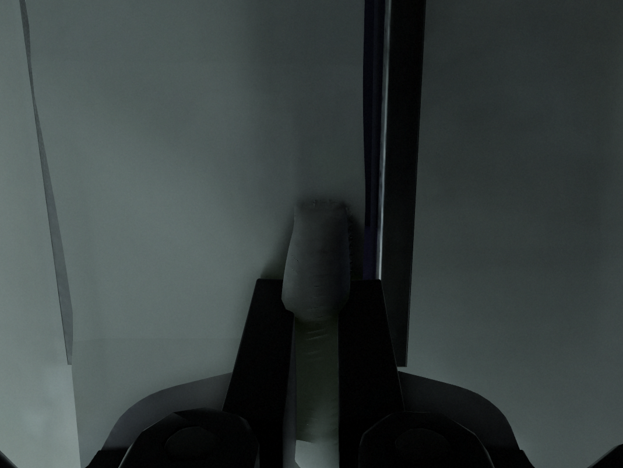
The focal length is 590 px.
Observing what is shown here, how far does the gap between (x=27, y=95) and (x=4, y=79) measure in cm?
1.2

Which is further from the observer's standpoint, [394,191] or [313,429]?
[394,191]

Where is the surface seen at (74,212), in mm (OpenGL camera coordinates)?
(-37, 3, -95)

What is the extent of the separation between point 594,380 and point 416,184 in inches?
6.18

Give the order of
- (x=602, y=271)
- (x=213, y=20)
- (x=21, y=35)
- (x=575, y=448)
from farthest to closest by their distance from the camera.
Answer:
(x=575, y=448) > (x=602, y=271) > (x=21, y=35) > (x=213, y=20)

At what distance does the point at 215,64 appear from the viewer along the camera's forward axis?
0.085 m

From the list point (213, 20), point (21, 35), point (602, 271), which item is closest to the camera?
point (213, 20)

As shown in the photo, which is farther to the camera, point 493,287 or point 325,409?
point 493,287

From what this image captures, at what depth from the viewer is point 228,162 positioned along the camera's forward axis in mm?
91

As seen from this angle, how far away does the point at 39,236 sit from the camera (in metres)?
0.314

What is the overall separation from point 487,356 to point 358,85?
0.279 meters

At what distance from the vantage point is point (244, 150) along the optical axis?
0.090 meters

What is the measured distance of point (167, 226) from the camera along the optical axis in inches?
3.75

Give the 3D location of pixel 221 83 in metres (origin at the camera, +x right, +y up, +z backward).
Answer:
(-0.013, 0.022, -0.086)

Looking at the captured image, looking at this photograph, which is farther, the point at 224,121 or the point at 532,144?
the point at 532,144

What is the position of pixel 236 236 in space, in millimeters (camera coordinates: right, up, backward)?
(-12, 0, -95)

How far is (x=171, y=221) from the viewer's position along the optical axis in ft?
0.311

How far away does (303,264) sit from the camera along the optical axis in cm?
8.5

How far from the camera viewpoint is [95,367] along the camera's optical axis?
0.104 metres

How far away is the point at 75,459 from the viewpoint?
358 millimetres

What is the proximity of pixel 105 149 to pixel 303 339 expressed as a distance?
41 millimetres

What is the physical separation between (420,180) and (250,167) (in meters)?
0.221

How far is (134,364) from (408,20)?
8.83 inches
